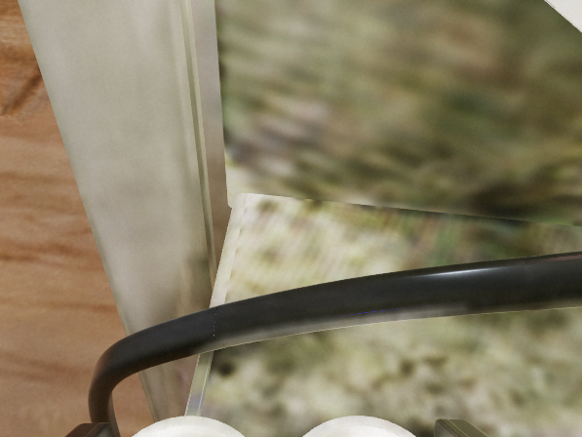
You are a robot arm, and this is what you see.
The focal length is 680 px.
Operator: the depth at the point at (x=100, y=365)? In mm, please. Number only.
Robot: 159
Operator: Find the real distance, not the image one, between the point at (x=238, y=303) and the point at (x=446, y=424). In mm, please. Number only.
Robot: 44
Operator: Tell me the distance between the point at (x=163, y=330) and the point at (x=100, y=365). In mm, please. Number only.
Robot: 27
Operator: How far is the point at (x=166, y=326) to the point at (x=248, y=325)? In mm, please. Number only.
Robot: 23
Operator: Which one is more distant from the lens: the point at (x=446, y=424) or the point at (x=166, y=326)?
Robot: point at (x=166, y=326)
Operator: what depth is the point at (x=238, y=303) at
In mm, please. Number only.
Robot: 132
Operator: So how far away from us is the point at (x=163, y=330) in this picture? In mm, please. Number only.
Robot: 142
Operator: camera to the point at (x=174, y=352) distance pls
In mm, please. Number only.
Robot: 139
